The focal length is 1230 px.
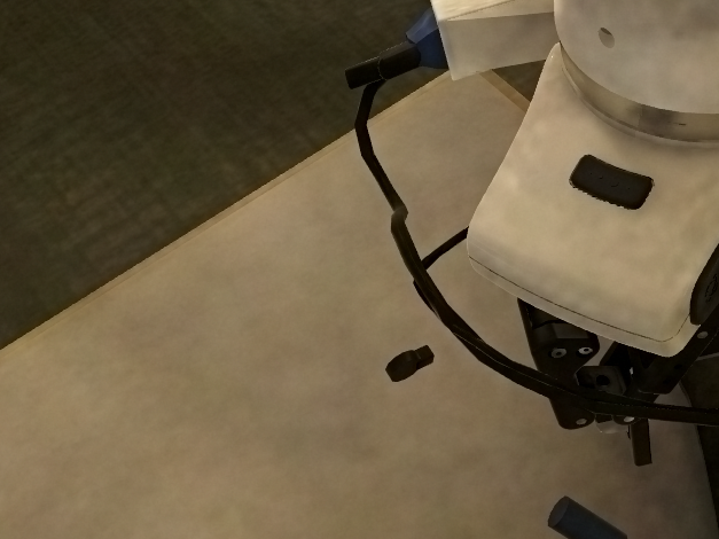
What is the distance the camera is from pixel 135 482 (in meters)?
0.567

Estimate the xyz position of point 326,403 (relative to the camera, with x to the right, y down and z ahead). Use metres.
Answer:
(-0.015, 0.061, 0.568)

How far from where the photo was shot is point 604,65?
30.7 centimetres

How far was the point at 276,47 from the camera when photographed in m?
1.432

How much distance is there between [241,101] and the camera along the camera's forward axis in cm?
138.9

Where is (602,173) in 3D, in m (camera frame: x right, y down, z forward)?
(0.063, -0.025, 0.314)

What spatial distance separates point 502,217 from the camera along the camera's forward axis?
32.3cm

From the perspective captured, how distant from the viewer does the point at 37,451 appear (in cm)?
59.1

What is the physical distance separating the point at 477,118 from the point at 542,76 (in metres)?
0.322

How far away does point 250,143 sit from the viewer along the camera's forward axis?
4.405 ft

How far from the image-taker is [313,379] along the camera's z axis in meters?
0.578

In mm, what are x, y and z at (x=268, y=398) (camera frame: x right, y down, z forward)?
(-41, 59, 577)

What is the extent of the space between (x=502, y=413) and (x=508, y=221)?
233 mm

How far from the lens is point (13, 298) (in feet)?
4.208
